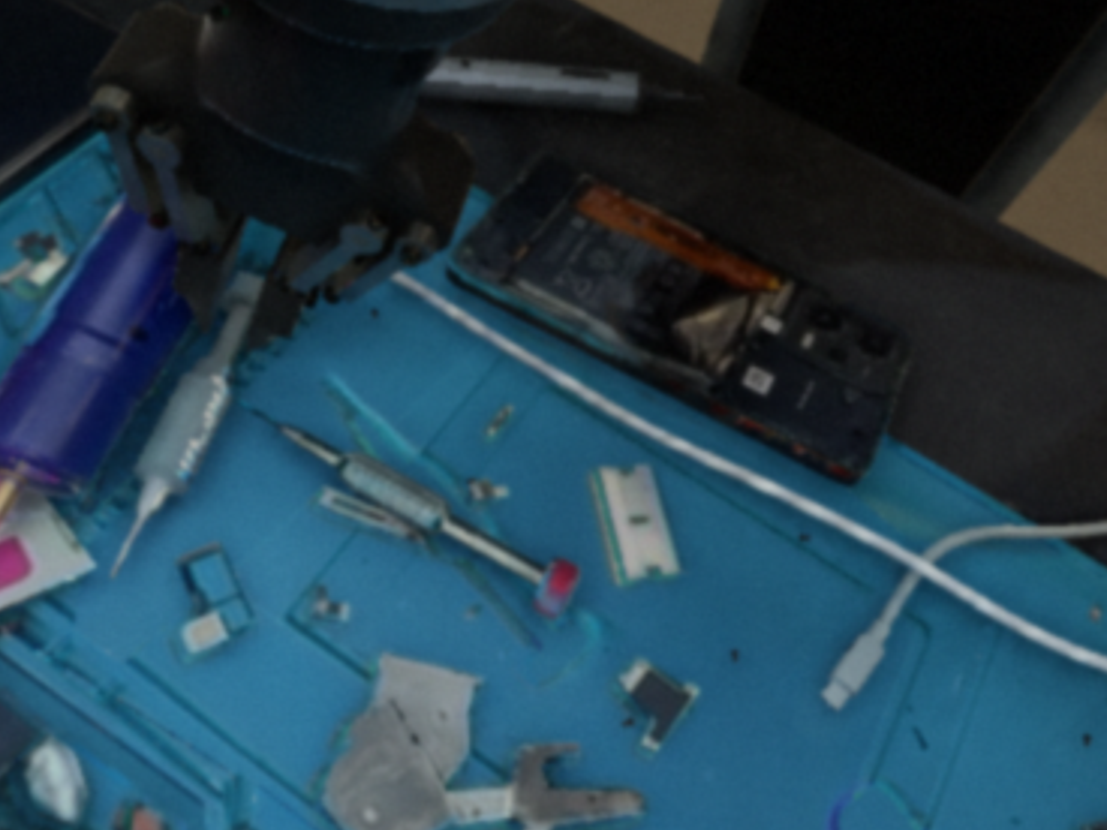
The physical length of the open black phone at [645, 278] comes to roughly 16.5 cm.
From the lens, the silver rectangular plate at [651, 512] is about 37.0 cm away.
